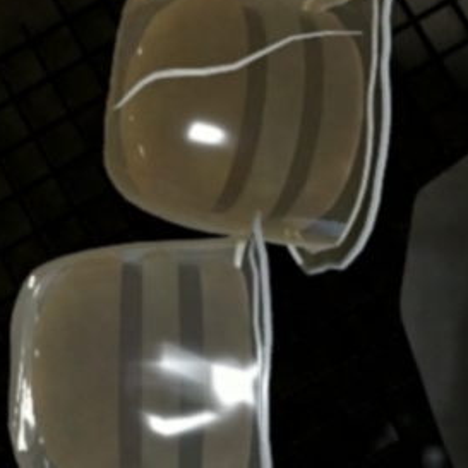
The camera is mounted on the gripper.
**Give the two-axis move, ignoring depth, that centers the gripper on the spot at (x=318, y=312). Use centimetres.**
2.4 to the right, 4.2 down

**How far should the end effector advance along its axis to be level with the wrapped food at (x=204, y=148)? Use centimetres.**
3.0

**Give me the side offset to the black wire basket at (x=436, y=57), measured from the fingertips. Use centimetres.**
4.1 to the right

**How far must the end effector move forward until its tips are level with the spot at (x=318, y=312)? Use centimetres.**
4.4

**How far am I from the spot at (x=0, y=228), measured at the fingertips? Use centimetres.**
6.7

**how far ahead of the gripper tips is the black wire basket at (x=436, y=57) along its axis
Use centimetres.**
6.1

